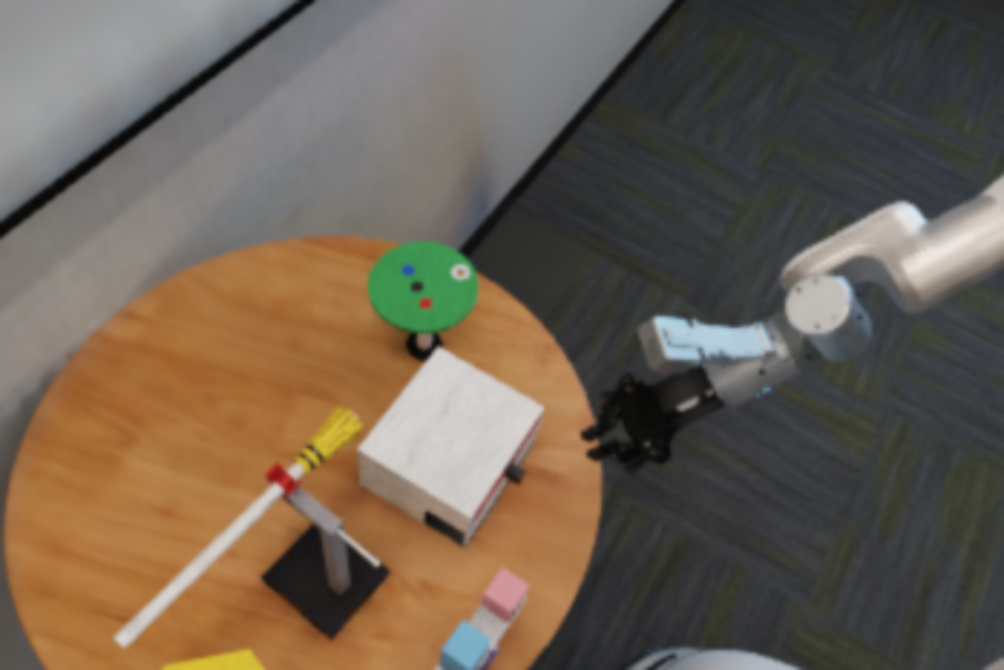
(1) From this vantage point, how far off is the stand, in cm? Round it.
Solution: 84cm
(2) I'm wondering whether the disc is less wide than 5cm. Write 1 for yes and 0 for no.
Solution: 0
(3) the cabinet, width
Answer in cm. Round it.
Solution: 14cm
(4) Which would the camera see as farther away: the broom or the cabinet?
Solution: the cabinet
